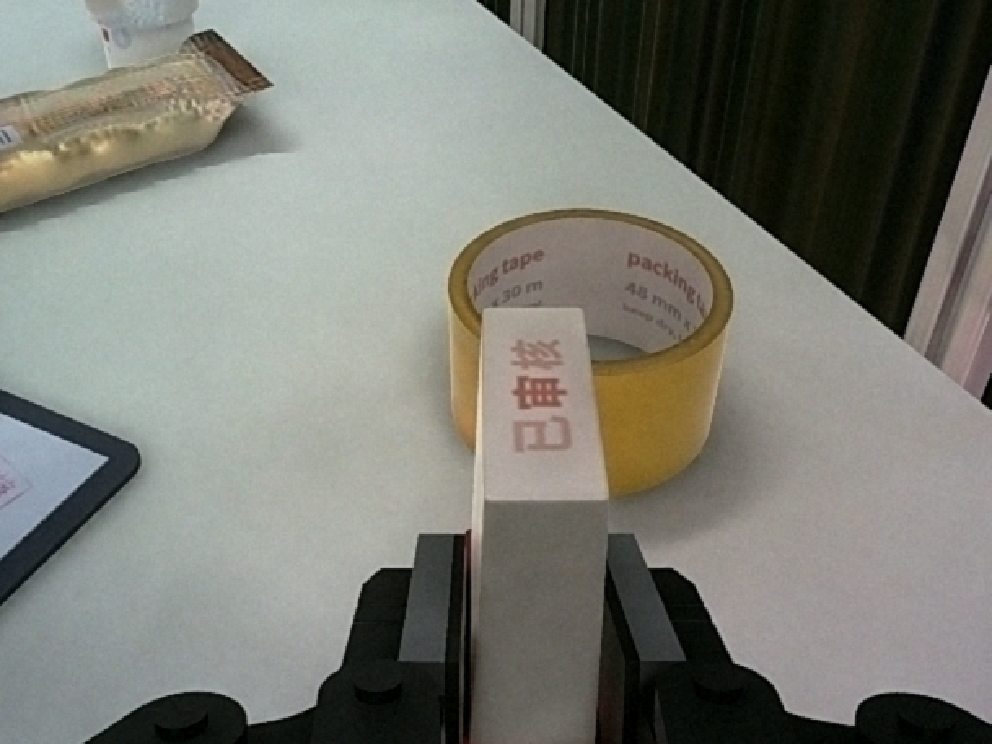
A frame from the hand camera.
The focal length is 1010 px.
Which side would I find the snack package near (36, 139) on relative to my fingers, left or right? Left
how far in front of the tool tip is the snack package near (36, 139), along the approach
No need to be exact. 31 cm
